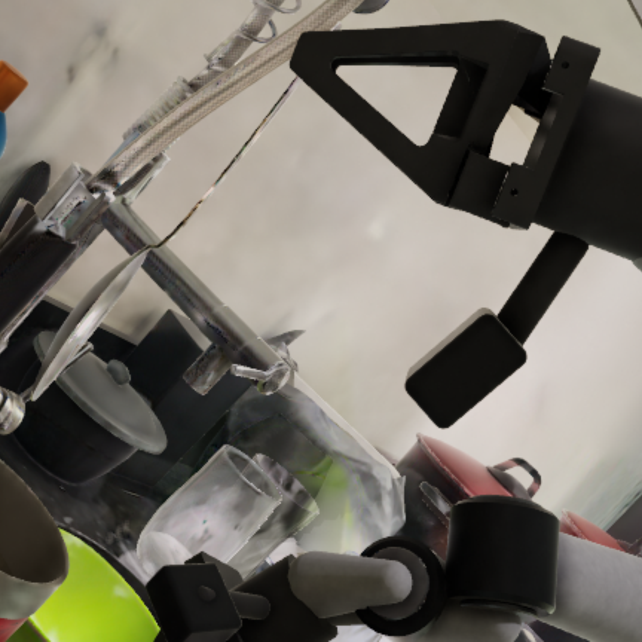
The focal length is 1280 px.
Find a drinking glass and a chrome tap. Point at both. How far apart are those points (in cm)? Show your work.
Drinking glass: at (216, 506), depth: about 104.5 cm
Chrome tap: at (33, 247), depth: about 67.5 cm
Gap across the image: about 23.9 cm
Depth gap = 104.5 - 67.5 = 37.0 cm
Total distance = sqrt(gap across the image^2 + depth gap^2) = sqrt(23.9^2 + 37.0^2) = 44.0 cm
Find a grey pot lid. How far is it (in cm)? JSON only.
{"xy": [131, 413], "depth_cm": 108.3}
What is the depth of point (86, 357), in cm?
111.1
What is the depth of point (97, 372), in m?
1.09
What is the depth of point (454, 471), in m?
1.42
